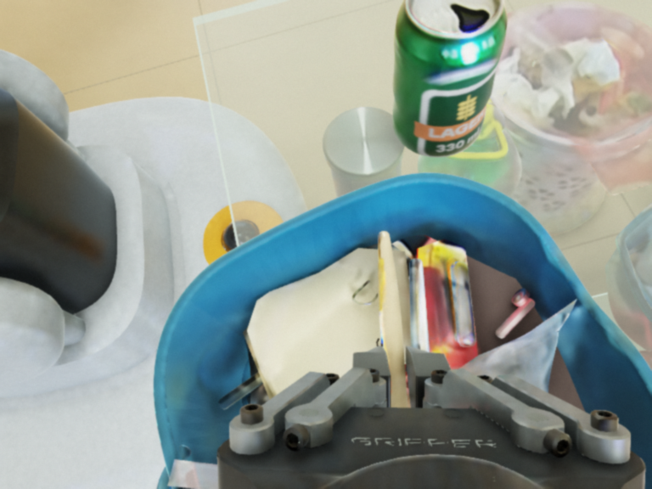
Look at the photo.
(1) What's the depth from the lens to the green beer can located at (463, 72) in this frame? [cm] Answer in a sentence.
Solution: The depth of the green beer can located at (463, 72) is 29.7 centimeters.
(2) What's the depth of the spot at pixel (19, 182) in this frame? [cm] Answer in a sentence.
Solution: The depth of the spot at pixel (19, 182) is 37.1 centimeters.
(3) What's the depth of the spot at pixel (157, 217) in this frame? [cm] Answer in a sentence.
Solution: The depth of the spot at pixel (157, 217) is 54.8 centimeters.
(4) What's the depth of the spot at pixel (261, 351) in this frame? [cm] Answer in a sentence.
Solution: The depth of the spot at pixel (261, 351) is 28.9 centimeters.
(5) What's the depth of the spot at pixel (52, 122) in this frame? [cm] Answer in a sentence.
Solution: The depth of the spot at pixel (52, 122) is 47.4 centimeters.
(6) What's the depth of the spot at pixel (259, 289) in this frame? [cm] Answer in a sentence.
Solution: The depth of the spot at pixel (259, 289) is 30.2 centimeters.
